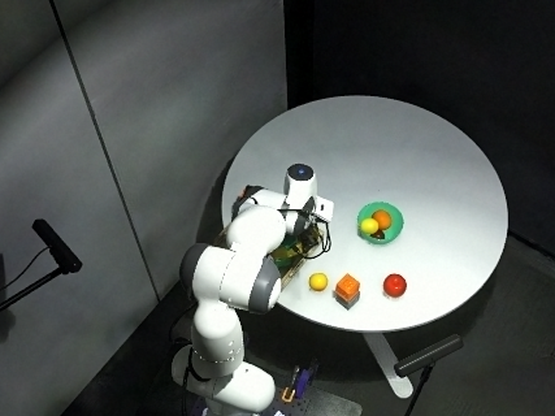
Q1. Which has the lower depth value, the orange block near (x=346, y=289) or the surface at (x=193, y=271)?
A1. surface at (x=193, y=271)

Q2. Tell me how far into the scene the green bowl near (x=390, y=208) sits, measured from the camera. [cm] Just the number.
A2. 241

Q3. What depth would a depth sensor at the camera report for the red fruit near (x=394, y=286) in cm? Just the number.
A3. 223

